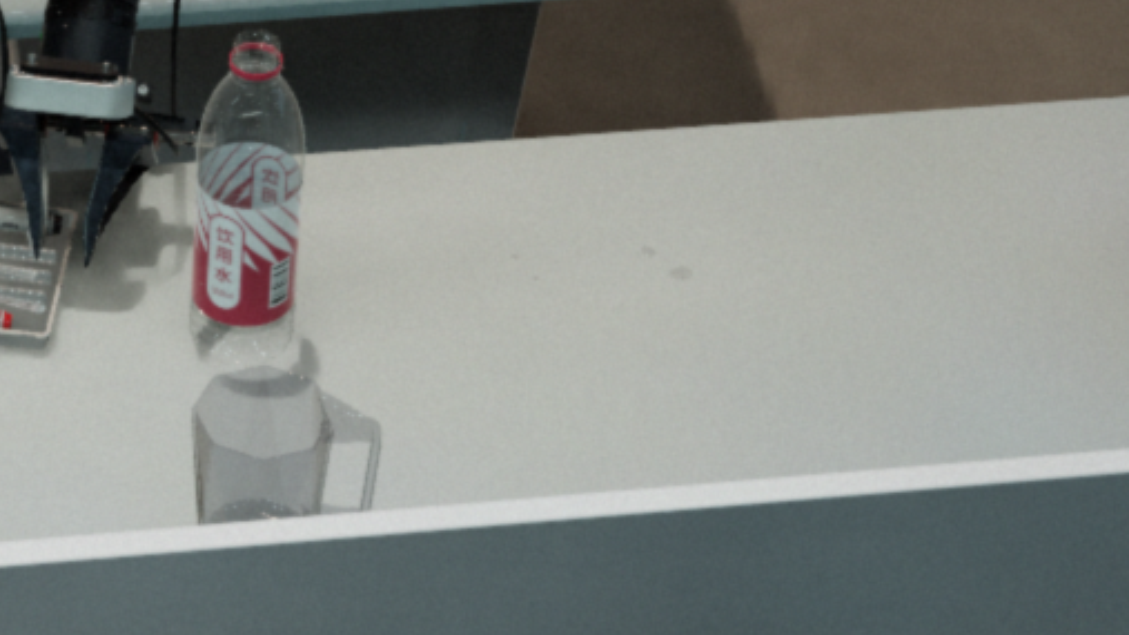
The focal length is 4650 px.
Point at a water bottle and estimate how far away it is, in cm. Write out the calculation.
Location: (257, 272)
Endpoints: (196, 195), (300, 200)
Span in the image = √((300 - 196)² + (200 - 195)²) = 104 px
Real span ≈ 6.1 cm
Distance = focal length · real span / span in the image = 4650 · 6.1 / 104 = 272.7 cm
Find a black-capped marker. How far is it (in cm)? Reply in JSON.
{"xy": [12, 219], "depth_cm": 288.9}
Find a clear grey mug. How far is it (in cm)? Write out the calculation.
Location: (246, 453)
Endpoints: (194, 448), (380, 433)
Span in the image = √((380 - 194)² + (448 - 433)²) = 187 px
Real span ≈ 10.6 cm
Distance = focal length · real span / span in the image = 4650 · 10.6 / 187 = 263.6 cm
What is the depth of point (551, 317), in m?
2.87
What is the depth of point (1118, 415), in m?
2.82
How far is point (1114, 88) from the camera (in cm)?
429.3
